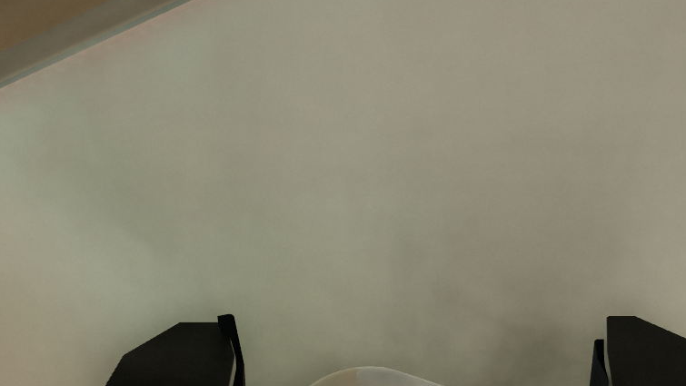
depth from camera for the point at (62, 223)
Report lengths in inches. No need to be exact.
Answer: I'd say 6 in.
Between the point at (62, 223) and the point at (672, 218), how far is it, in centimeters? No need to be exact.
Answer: Close to 7 cm.
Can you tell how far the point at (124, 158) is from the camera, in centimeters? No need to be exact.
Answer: Its depth is about 15 cm.
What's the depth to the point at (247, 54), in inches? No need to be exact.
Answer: 6 in, roughly.
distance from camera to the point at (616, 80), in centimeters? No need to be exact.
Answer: Somewhere near 14 cm.
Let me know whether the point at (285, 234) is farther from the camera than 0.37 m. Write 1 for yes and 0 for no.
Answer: 0
